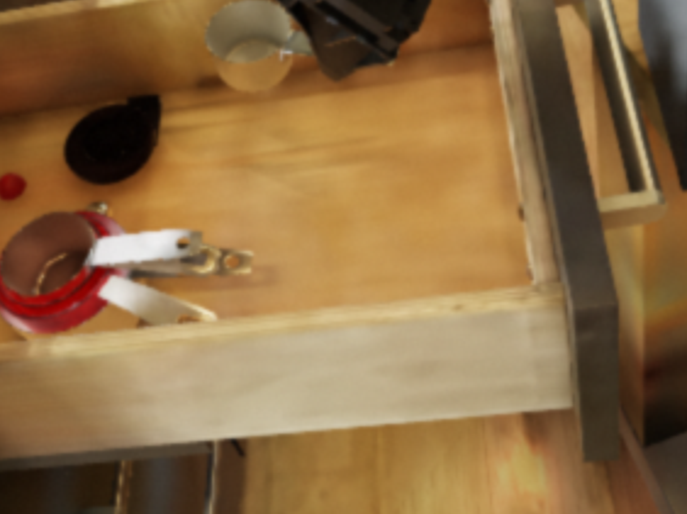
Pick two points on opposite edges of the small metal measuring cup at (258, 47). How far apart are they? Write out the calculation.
Real size ≈ 5.8 cm
Edges: (236, 2), (276, 82)
Size in the image = sqrt((276 - 236)^2 + (82 - 2)^2) = 89 px
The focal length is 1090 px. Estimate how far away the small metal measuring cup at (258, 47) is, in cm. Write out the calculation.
Depth = focal length * real size / size in the image = 1090 * 5.8 / 89 = 71.0 cm
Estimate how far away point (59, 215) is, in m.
0.638
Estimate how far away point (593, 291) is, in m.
0.456
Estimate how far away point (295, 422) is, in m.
0.581
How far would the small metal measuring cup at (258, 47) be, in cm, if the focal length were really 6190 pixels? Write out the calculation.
Depth = focal length * real size / size in the image = 6190 * 5.8 / 89 = 403.4 cm
